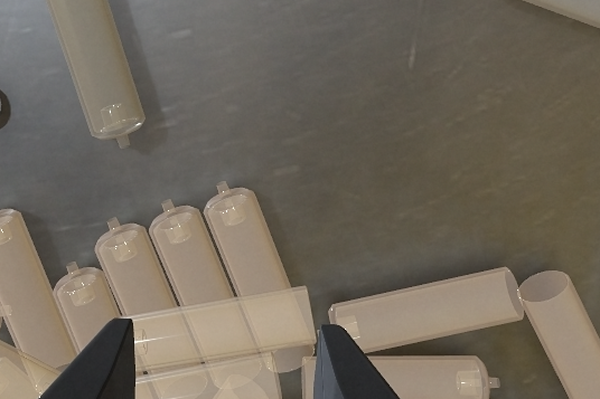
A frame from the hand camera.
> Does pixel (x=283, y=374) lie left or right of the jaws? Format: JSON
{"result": "right"}
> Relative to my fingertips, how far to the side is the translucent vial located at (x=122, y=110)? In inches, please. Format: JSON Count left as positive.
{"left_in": 1.1}
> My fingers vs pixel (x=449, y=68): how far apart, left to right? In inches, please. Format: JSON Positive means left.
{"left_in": -2.2}
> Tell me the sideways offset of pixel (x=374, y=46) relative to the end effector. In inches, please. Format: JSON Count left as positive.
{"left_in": -1.4}
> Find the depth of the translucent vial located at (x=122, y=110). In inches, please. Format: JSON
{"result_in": 7.4}
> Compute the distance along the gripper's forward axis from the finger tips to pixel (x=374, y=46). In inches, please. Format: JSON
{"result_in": 4.1}
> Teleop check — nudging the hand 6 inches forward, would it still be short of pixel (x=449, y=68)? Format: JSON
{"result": false}
